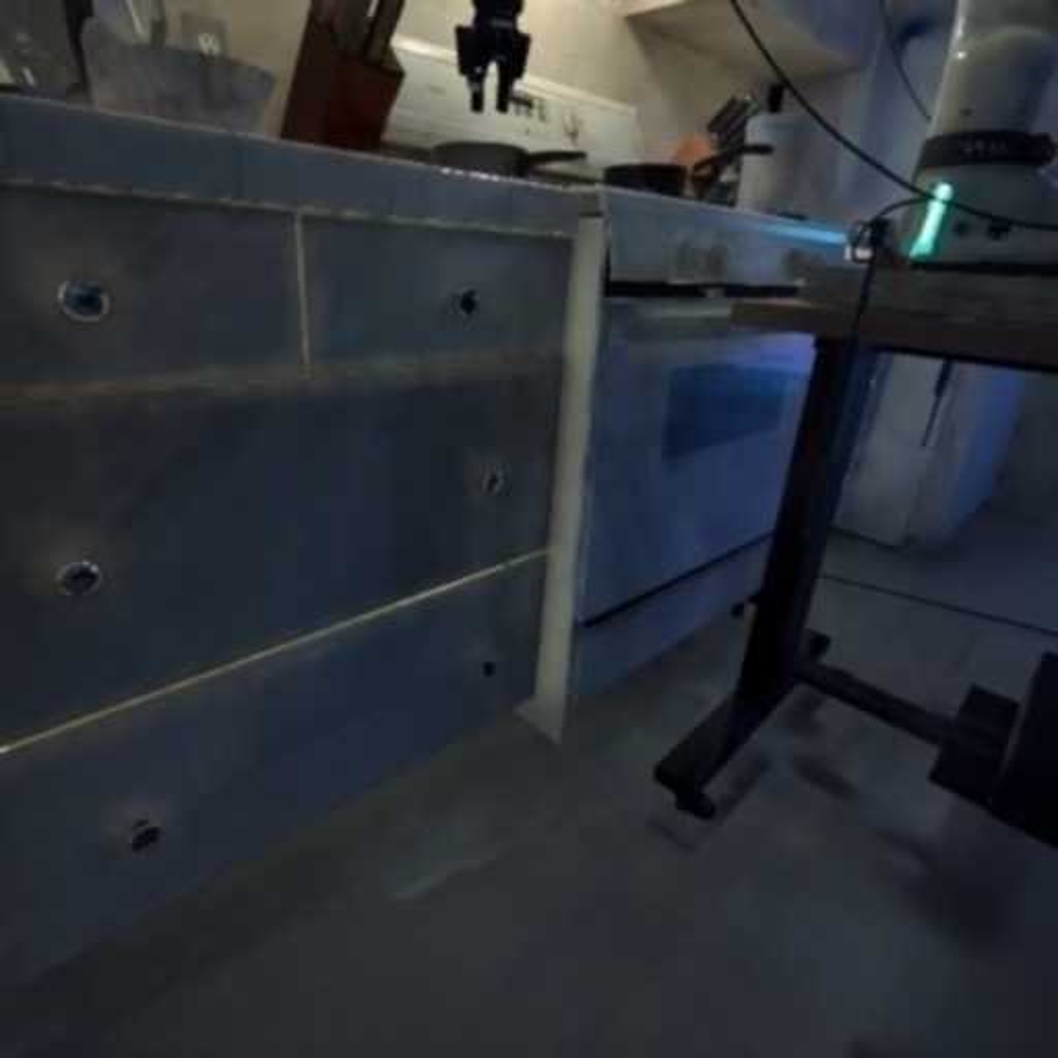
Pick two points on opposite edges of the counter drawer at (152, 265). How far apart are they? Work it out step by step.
Physical size ≈ 15.3 cm
Edge pixels: (152, 198), (152, 387)
Size in the image = 387 − 198 = 189 px
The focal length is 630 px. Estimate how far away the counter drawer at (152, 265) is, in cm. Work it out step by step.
Depth = focal length × physical size ÷ size in the image = 630 × 15.3 ÷ 189 = 51.0 cm
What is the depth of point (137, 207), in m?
0.500
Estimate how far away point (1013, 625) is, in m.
1.701
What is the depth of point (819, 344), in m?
0.719
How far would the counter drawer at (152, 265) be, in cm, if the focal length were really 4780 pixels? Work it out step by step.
Depth = focal length × physical size ÷ size in the image = 4780 × 15.3 ÷ 189 = 387.0 cm
